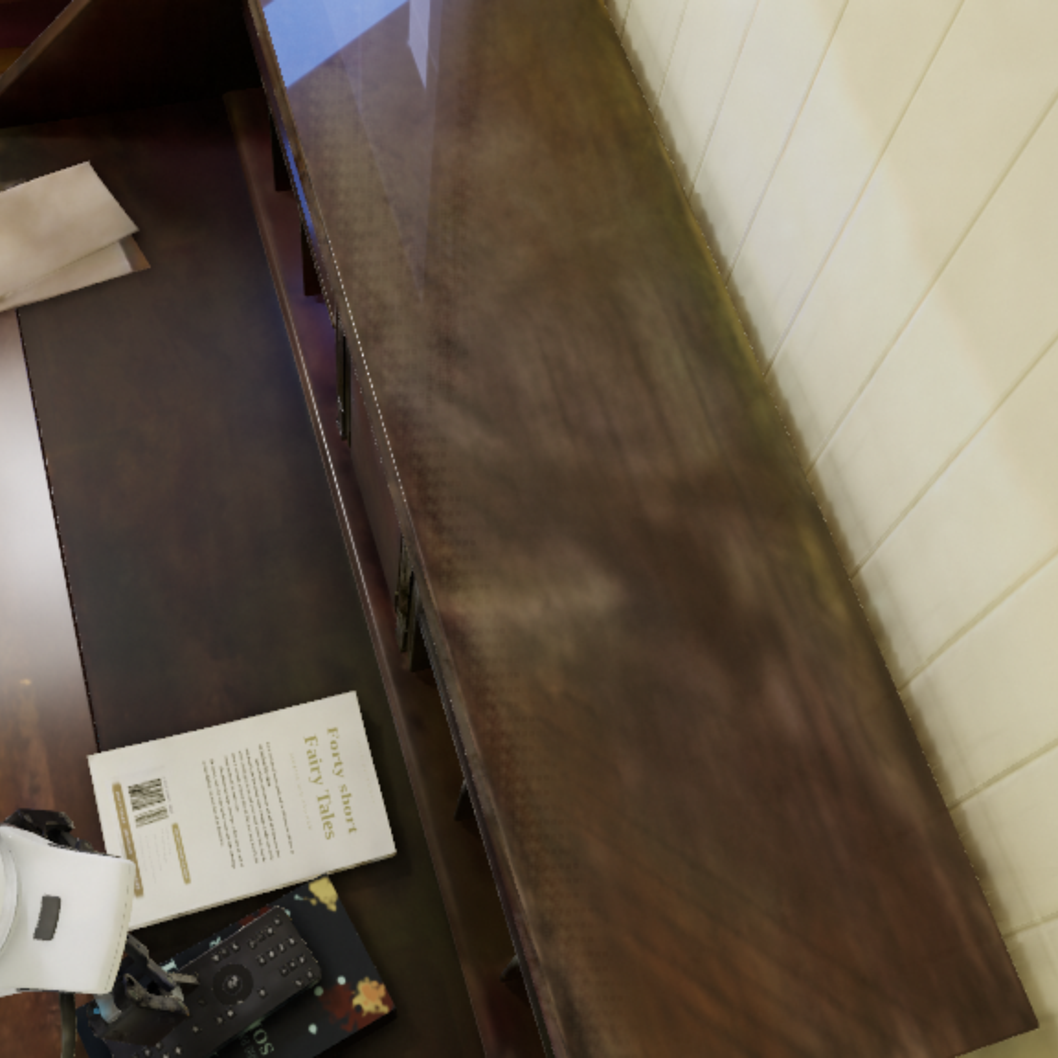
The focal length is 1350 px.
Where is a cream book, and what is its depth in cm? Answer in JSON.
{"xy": [320, 779], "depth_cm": 101.3}
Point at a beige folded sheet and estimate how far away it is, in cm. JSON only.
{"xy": [72, 217], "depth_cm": 121.0}
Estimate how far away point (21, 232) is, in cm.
119.9
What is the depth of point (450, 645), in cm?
82.6
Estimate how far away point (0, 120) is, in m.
1.243
